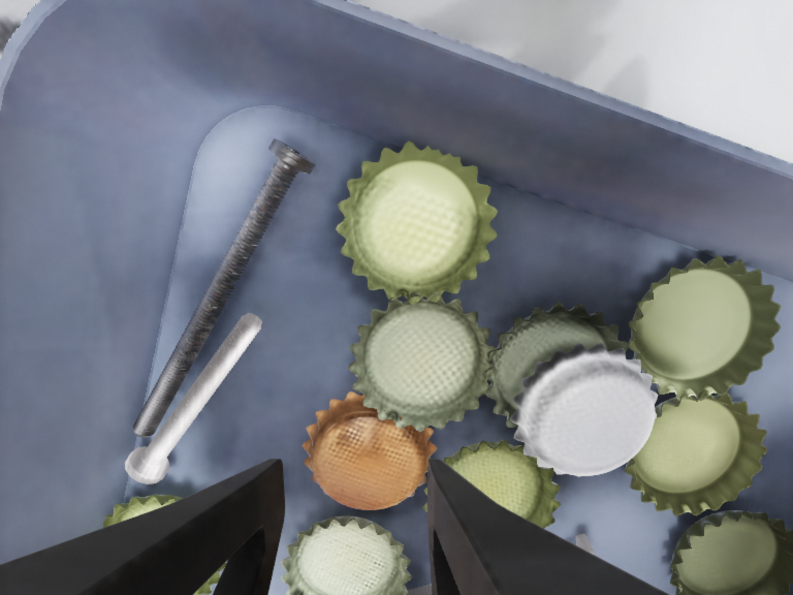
Determine the axial distance between the fingertips and pixel (726, 420). In centimeters, please. 0.9
How far ahead of the fingertips is pixel (315, 326), measured along the gripper's pointing direction? In centimeters, please. 1.0
left or right of the gripper, the green bottle cap seen at (717, 299)? right
Looking down from my wrist, is pixel (763, 423) off to my left? No
How much should the claw move across and up or down to aim at pixel (726, 420)? In centimeters, please. Use signs: + is right and up. (+8.7, +1.1)
Depth estimate for the green bottle cap seen at (717, 299), please. In centimeters, please. 9.8
What two moves in the plane perpendicular to the gripper's axis would put the TCP in line with pixel (315, 326)? In centimeters, please. Count right and up as positive. (-0.9, +3.4)
